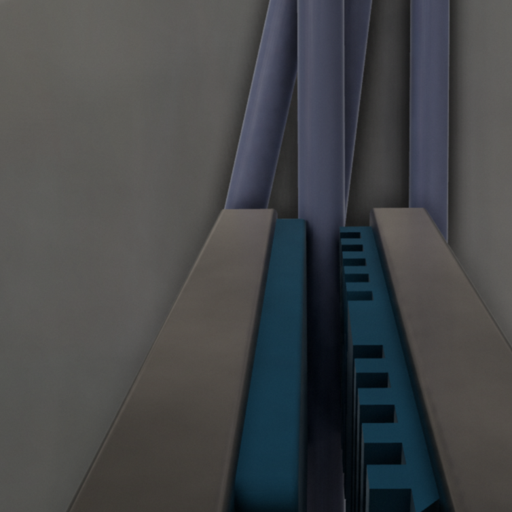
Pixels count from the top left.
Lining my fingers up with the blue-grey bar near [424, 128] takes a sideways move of 0.013 m to the right.
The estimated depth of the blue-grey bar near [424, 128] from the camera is 0.093 m.
